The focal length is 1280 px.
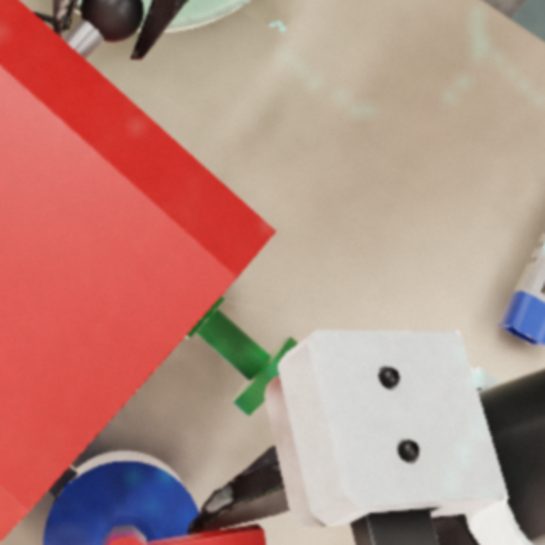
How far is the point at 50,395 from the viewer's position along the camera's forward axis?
39.4 centimetres

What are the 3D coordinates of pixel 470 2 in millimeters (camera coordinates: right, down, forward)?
(89, -121, 568)

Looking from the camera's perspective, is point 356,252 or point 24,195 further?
point 356,252

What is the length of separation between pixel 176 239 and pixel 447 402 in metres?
0.106

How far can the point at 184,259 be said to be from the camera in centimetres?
40.2

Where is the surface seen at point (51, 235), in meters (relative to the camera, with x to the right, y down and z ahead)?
(-0.068, -0.011, 0.398)

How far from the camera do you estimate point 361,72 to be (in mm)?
559

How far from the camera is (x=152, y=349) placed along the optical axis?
0.399 metres

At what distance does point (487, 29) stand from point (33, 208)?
0.257 metres

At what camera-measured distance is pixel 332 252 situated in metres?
0.552

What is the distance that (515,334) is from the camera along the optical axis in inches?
21.87

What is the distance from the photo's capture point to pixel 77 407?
0.395 m

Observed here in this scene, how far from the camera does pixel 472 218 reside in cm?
56.1

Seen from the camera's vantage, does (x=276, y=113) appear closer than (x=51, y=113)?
No

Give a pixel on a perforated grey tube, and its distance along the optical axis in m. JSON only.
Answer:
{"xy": [530, 307], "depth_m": 0.543}

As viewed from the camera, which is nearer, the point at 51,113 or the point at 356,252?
the point at 51,113

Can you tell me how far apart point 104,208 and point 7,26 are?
0.228ft

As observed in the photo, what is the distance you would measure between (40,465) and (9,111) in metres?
0.110
